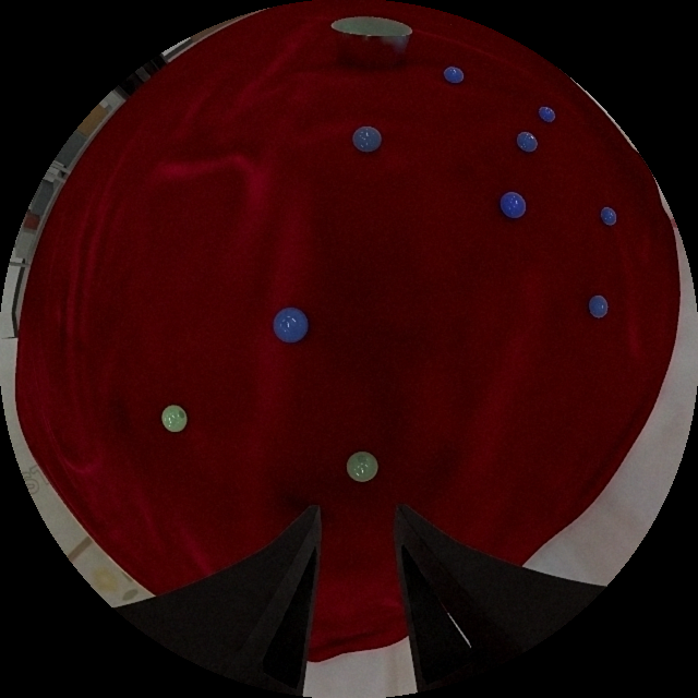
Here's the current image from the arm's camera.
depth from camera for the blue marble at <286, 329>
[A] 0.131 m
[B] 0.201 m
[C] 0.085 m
C
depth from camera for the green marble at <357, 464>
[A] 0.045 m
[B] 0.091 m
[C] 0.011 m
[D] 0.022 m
B
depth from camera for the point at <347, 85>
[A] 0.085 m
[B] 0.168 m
A
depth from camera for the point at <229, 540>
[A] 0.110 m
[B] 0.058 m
A
